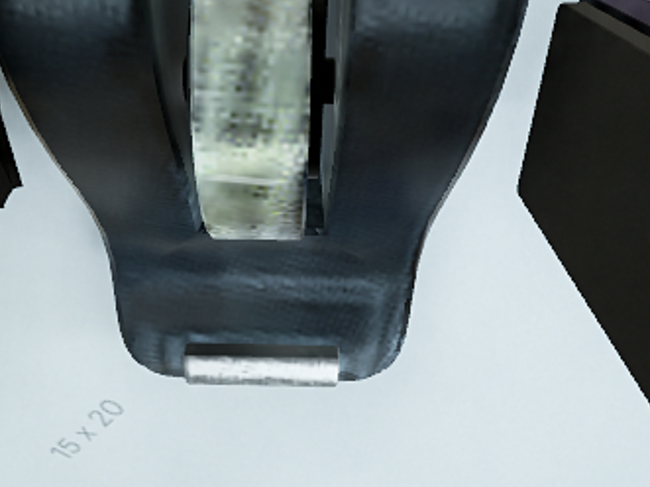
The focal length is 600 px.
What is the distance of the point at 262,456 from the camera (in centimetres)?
16.4

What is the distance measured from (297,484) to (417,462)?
33 millimetres

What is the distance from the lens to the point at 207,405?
15.2 centimetres

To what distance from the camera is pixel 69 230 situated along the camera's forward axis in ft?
0.398

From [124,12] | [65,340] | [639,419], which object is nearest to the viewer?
[124,12]

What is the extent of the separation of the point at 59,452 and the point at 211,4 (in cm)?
14.5

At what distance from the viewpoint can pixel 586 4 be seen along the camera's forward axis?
72mm

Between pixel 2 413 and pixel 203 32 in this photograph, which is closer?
pixel 203 32

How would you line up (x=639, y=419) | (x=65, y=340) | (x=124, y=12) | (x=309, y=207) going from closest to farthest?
(x=124, y=12) < (x=309, y=207) < (x=65, y=340) < (x=639, y=419)

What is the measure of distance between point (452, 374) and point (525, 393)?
0.020m

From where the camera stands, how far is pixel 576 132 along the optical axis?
7.0 centimetres

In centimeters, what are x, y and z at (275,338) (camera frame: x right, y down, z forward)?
(-0.8, 1.5, 9.9)

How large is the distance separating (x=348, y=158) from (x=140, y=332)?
4.8cm

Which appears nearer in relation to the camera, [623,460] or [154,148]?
[154,148]

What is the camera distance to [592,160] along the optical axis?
0.066 m

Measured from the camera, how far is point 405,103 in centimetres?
6.4

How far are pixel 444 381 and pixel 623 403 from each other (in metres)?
0.045

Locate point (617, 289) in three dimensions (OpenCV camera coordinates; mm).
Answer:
(29, 4, 62)

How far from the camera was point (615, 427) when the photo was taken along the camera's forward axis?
0.528 feet

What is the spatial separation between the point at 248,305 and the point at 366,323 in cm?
1.9

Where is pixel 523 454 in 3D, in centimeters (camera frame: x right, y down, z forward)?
(5.1, 5.4, 16.6)

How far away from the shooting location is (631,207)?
0.193 ft

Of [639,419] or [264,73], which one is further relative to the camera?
[639,419]
